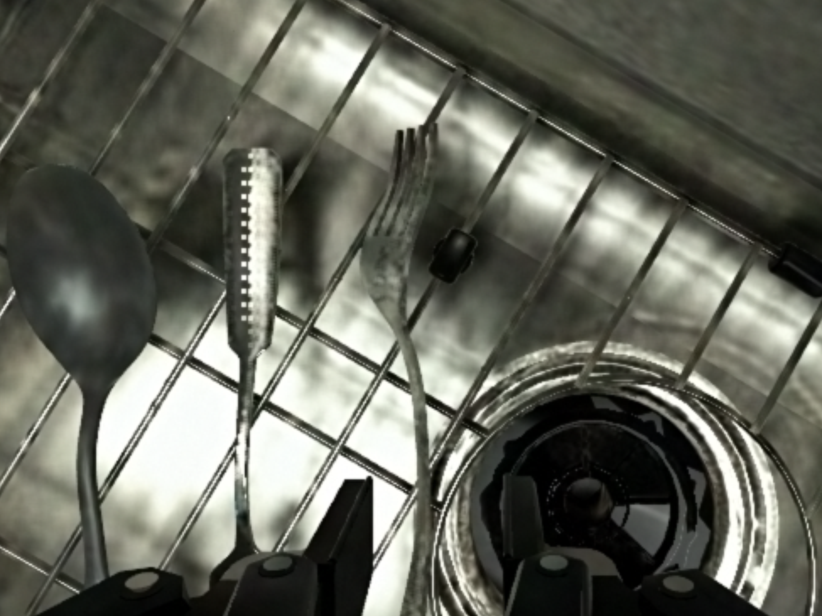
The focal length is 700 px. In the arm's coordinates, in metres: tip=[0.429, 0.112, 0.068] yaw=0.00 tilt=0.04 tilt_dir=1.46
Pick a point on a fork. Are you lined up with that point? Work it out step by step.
Fork: pixel (389, 270)
Spot straight below the gripper: (461, 415)
Gap right in the picture ≈ -0.018 m
Gap up in the picture ≈ 0.052 m
Picture right, in the arm's axes = (cos(yaw), sin(yaw)) = (cos(0.00), sin(0.00)) = (1.000, 0.000)
Picture up, in the arm's axes = (-sin(yaw), cos(yaw)) = (0.000, 1.000)
Move = gap right · picture right + gap up · picture up = -0.018 · (1.000, 0.000) + 0.052 · (0.000, 1.000) = (-0.018, 0.052) m
Goal = tip + move = (0.429, 0.112) + (-0.018, 0.052) = (0.411, 0.164) m
Distance to move = √((-0.018)² + 0.052²) = 0.055 m
Lined up (within 0.02 m)? 0.055 ≥ 0.02, so no
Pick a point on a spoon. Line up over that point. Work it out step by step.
Spoon: pixel (97, 299)
Spot straight below the gripper: (461, 415)
Gap right in the picture ≈ -0.107 m
Gap up in the picture ≈ 0.043 m
Picture right, in the arm's axes = (cos(yaw), sin(yaw)) = (cos(0.00), sin(0.00)) = (1.000, 0.000)
Picture up, in the arm's axes = (-sin(yaw), cos(yaw)) = (0.000, 1.000)
Move = gap right · picture right + gap up · picture up = -0.107 · (1.000, 0.000) + 0.043 · (0.000, 1.000) = (-0.107, 0.043) m
Goal = tip + move = (0.429, 0.112) + (-0.107, 0.043) = (0.322, 0.155) m
Distance to move = √((-0.107)² + 0.043²) = 0.115 m
Lined up already (within 0.02 m)? 0.115 ≥ 0.02, so no
